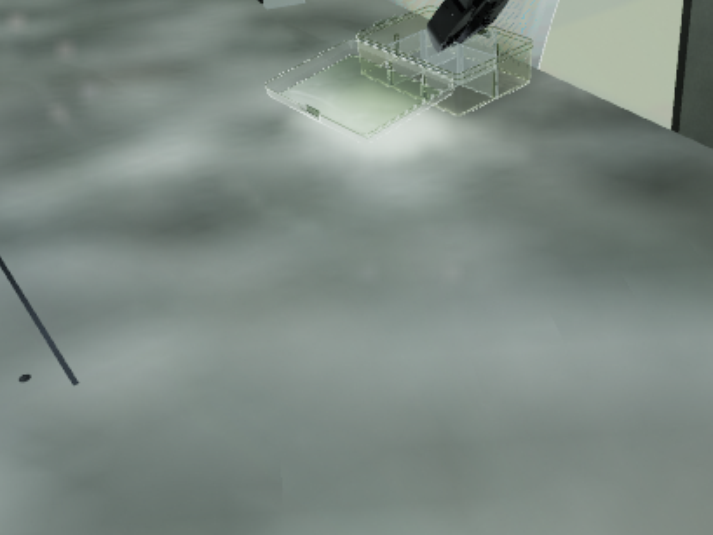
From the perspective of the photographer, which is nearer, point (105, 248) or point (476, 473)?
point (476, 473)

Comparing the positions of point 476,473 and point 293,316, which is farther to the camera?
point 293,316

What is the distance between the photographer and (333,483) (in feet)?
1.888

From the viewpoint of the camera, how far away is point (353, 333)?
0.684 meters

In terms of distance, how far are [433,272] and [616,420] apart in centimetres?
19.8

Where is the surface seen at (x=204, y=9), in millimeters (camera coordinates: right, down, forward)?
(-198, -340, 1246)

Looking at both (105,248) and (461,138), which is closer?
(105,248)

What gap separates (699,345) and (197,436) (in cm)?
33.6

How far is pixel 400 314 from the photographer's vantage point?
69.6 cm

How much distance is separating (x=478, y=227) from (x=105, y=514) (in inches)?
14.16

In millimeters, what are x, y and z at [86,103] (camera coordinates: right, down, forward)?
(-286, -177, 1035)

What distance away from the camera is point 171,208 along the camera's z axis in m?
0.844

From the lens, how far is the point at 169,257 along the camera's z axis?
783mm

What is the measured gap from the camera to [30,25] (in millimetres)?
1243

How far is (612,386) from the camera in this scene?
2.017 feet

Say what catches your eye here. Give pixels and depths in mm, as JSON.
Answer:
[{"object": "clear plastic box", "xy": [370, 100], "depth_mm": 932}]

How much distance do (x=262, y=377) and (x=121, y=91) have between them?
20.30 inches

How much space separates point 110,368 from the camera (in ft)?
2.229
